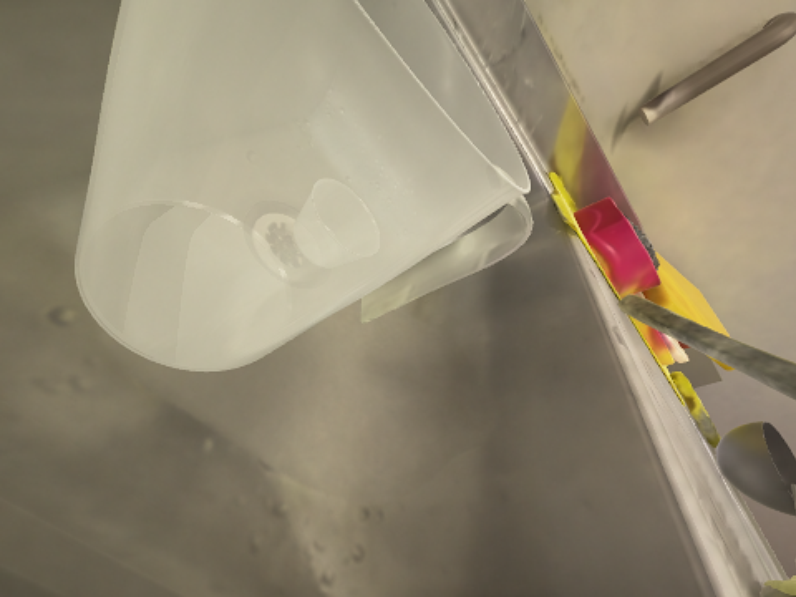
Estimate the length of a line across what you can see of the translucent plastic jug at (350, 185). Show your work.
True size ≈ 12.5 cm
Edges: (88, 185), (530, 185)
Size in pixels = 530 − 88 = 442 px
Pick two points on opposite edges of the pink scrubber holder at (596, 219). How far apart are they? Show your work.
True size ≈ 11.1 cm
Edges: (591, 204), (643, 290)
Size in pixels = √((643 − 591)² + (290 − 204)²) = 100 px
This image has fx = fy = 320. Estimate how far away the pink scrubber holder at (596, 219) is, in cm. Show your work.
Depth = focal length × true size ÷ size in pixels = 320 × 11.1 ÷ 100 = 35.5 cm
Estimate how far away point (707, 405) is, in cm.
54.5
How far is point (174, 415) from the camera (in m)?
0.143
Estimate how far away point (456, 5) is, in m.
0.331
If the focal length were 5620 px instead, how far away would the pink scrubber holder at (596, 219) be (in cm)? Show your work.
Depth = focal length × true size ÷ size in pixels = 5620 × 11.1 ÷ 100 = 623.8 cm
